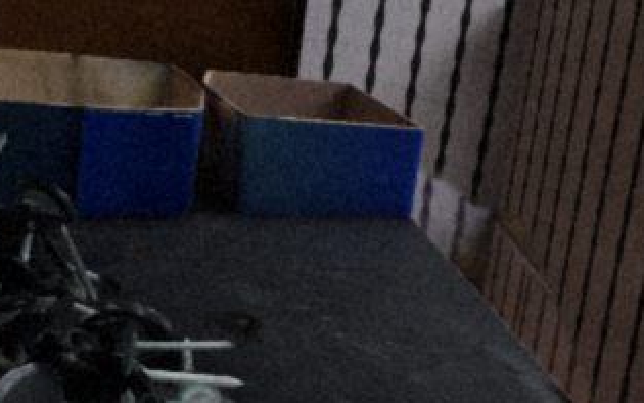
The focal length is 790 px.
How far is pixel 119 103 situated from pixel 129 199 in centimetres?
18.4

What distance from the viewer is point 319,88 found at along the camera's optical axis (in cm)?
66.6

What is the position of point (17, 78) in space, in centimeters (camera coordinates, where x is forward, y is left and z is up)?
(61.3, 21.8, 9.2)

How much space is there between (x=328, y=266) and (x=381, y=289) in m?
0.036

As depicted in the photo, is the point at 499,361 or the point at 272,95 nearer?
the point at 499,361

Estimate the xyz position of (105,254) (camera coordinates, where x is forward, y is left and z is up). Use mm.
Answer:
(424, 105, -24)

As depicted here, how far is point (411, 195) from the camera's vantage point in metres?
0.530

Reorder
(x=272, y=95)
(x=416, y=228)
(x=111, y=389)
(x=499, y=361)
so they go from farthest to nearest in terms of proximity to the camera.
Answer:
(x=272, y=95)
(x=416, y=228)
(x=499, y=361)
(x=111, y=389)

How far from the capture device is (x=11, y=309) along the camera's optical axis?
0.287 metres

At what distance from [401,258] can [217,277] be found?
4.23 inches

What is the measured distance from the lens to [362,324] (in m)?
0.373

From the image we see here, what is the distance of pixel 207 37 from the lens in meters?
1.557

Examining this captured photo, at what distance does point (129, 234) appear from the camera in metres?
0.454

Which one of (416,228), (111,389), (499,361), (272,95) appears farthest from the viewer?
(272,95)

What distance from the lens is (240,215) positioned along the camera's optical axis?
50.2 centimetres

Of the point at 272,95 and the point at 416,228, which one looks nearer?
the point at 416,228

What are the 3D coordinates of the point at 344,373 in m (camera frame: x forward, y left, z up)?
(0.329, -0.011, -0.068)

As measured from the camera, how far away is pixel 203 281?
40.3 cm

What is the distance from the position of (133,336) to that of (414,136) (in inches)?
11.92

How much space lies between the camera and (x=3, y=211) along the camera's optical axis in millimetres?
343

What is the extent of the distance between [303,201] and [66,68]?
0.232 m

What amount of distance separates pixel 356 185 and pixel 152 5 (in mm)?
1130
